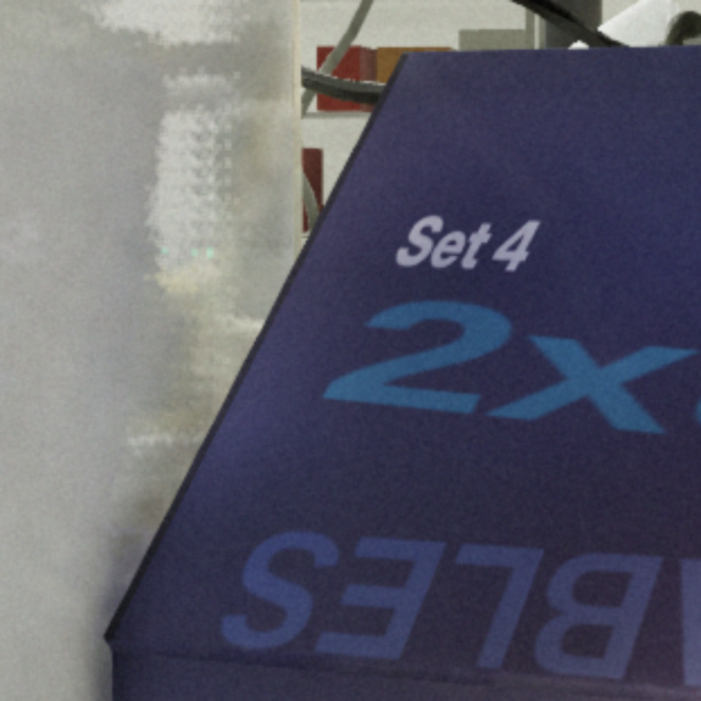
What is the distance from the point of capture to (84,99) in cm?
35.1

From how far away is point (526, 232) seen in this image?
0.39m

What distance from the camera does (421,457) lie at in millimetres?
362

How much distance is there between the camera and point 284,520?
361 mm

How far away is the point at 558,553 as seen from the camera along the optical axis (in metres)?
0.34

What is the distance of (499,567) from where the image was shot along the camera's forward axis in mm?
341

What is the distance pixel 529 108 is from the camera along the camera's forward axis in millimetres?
415

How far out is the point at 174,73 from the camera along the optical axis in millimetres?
387

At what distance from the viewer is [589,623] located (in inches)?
12.93
